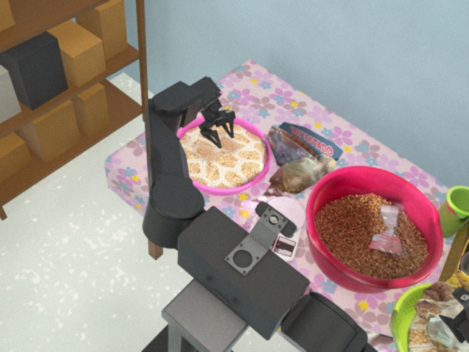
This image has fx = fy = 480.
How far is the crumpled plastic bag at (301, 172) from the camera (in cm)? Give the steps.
Physical span ≈ 22.2 cm
Endpoints: (276, 186), (331, 157)
Span in the image = √((331 - 276)² + (186 - 157)²) = 62 px
Depth = focal length × physical span / span in the image = 480 × 22.2 / 62 = 171.9 cm
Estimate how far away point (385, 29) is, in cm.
178.6
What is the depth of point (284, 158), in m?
1.746
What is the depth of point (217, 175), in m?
1.594
